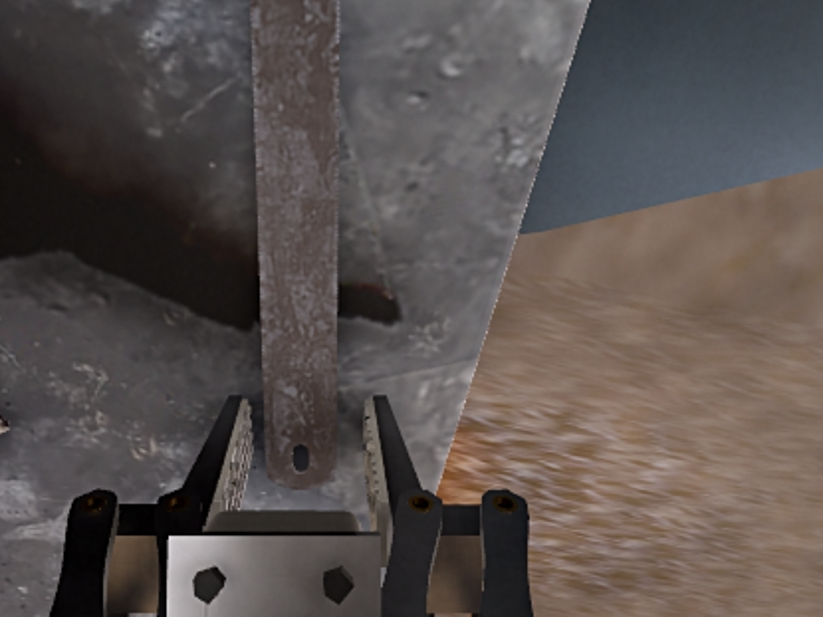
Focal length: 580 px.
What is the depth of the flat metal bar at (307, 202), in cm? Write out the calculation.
Actual size ≈ 2.4 cm
Edge pixels: (258, 202), (338, 202)
Size in pixels = 338 - 258 = 80 px
Distance = focal length * actual size / size in pixels = 580 * 2.4 / 80 = 17.4 cm
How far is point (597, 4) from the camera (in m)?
0.41
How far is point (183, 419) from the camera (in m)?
0.20
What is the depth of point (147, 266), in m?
0.18
